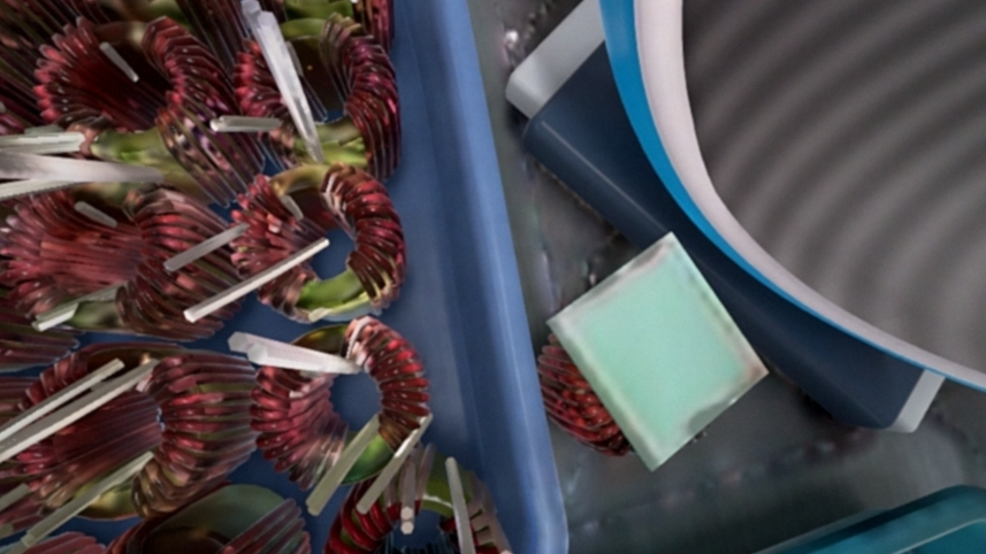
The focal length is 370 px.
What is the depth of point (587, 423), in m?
0.100
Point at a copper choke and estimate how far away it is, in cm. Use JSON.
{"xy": [274, 215], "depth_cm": 9.7}
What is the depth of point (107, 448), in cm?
9.4
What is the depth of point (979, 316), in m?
0.078
